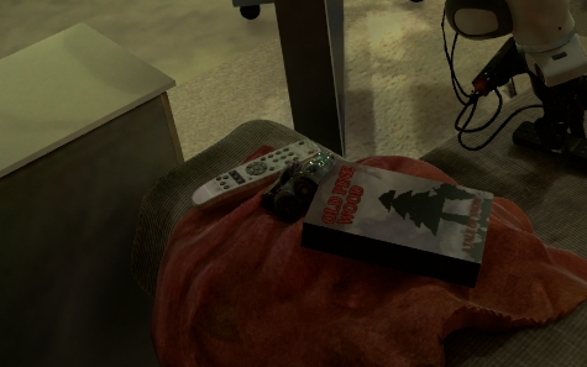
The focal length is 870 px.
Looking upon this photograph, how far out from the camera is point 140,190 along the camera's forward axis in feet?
3.919

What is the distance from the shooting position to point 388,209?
0.861 metres

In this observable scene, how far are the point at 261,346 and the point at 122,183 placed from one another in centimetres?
41.5

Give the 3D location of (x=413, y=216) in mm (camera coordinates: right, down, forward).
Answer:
(117, 33, 855)

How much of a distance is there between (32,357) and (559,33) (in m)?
0.874

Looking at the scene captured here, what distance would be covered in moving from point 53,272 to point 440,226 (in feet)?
1.848

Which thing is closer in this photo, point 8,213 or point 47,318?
point 8,213

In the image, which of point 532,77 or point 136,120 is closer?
point 136,120

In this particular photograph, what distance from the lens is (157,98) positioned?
3.760ft

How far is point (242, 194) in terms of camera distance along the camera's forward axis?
1.011m

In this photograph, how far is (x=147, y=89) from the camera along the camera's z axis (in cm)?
114.0

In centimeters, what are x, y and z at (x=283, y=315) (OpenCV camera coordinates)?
(-1.0, 12.8, 84.5)

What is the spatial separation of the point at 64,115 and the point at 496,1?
62.5 cm

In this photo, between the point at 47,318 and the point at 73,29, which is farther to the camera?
the point at 73,29

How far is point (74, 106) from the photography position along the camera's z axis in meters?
1.130

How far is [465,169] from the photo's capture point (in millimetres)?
1448

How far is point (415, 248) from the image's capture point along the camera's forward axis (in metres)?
0.820

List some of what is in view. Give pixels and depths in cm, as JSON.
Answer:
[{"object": "book", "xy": [396, 206], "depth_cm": 86.5}]
